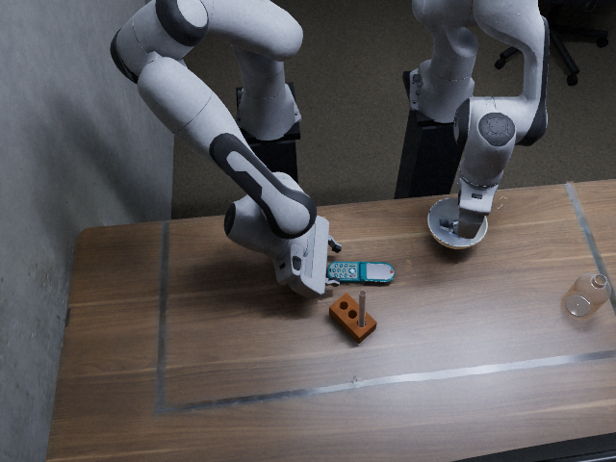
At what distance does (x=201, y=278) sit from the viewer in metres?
1.352

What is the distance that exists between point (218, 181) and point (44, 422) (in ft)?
5.209

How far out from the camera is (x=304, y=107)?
2847mm

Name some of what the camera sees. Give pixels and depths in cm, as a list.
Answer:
- teal flip phone (342, 272): 133.0 cm
- orange brown block (337, 305): 126.3 cm
- clear bottle (582, 299): 120.2 cm

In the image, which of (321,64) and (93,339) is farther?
(321,64)

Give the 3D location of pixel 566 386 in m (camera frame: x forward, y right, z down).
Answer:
(1.192, 0.546, 0.328)

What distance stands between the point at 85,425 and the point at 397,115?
2.103 metres

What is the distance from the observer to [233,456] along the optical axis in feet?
3.718

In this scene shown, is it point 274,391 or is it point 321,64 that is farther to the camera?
point 321,64

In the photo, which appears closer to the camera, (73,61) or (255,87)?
(255,87)

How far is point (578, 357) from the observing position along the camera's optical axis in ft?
4.019

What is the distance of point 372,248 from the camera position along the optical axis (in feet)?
4.542

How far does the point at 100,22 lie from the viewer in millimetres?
1800

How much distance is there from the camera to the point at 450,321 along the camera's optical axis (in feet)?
4.189

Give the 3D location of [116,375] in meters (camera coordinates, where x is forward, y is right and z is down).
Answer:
(1.229, -0.416, 0.315)

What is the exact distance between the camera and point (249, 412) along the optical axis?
46.44 inches

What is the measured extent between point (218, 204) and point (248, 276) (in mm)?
1237

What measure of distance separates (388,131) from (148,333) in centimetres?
179.8
